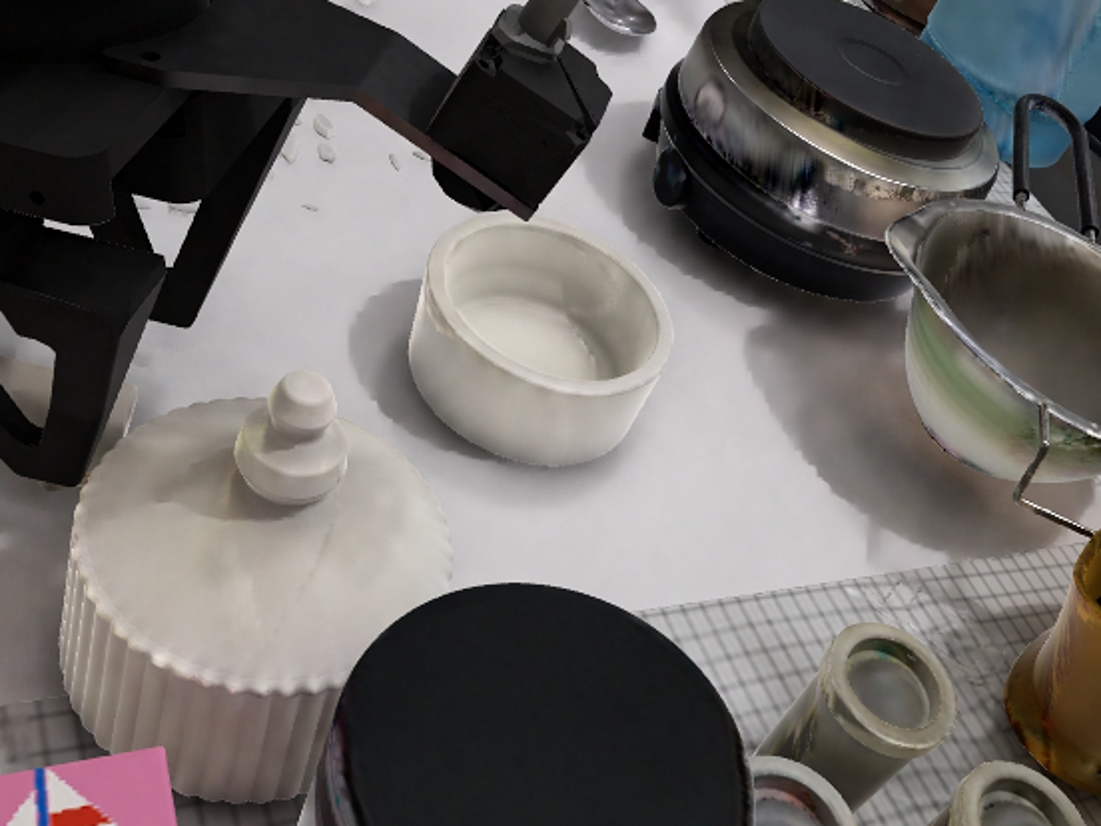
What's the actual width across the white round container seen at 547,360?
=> It measures about 7.2 centimetres.
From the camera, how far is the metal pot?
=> The camera is 46.1 centimetres from the metal pot.
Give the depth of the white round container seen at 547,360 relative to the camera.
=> It's 37.5 centimetres away.
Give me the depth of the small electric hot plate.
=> Maybe 41.6 centimetres.
